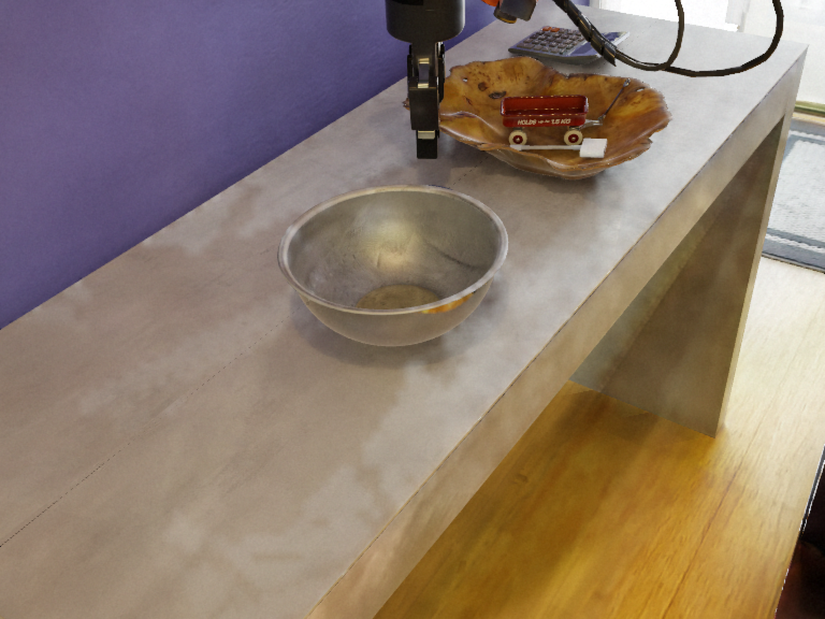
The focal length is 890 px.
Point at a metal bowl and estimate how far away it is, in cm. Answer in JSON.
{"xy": [342, 256], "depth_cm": 84.3}
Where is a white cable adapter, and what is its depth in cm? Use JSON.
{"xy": [587, 145], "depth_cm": 100.2}
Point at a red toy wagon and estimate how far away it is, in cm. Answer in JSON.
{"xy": [555, 105], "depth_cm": 105.3}
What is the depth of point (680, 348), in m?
1.62
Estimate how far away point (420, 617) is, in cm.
143.6
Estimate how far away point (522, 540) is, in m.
1.54
